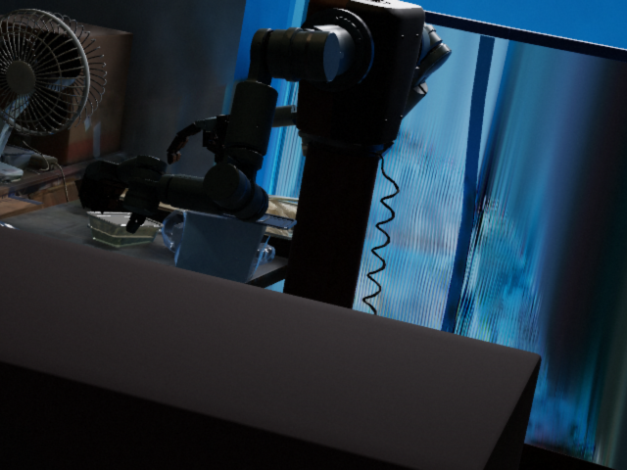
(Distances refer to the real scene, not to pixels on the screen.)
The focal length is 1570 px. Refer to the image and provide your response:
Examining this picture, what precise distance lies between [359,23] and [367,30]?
2.2cm

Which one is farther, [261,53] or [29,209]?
[29,209]

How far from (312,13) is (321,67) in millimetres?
335

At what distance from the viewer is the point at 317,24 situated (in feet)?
10.35

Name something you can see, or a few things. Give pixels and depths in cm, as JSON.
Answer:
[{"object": "white electric fan", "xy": [49, 49], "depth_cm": 357.8}, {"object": "cardboard box", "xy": [17, 206], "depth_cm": 360.6}, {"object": "lidded container", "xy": [115, 229], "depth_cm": 327.4}, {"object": "blue plastic lid", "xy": [273, 220], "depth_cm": 331.3}]

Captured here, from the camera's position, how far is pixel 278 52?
2926 millimetres

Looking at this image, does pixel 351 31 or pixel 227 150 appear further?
pixel 351 31

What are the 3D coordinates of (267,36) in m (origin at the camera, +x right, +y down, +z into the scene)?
(-0.086, -0.373, 2.953)

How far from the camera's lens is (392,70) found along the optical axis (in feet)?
10.60

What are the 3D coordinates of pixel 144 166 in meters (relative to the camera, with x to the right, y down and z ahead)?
(-0.329, -0.132, 3.054)

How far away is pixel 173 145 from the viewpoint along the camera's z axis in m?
3.70

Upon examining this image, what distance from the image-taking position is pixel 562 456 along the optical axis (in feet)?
10.63

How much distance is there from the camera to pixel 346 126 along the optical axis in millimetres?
3246

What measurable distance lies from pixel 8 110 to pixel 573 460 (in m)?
1.56

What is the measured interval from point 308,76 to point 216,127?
75.0 cm

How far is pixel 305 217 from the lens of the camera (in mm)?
3353

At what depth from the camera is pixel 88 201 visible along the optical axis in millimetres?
3249

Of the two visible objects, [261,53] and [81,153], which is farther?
[81,153]
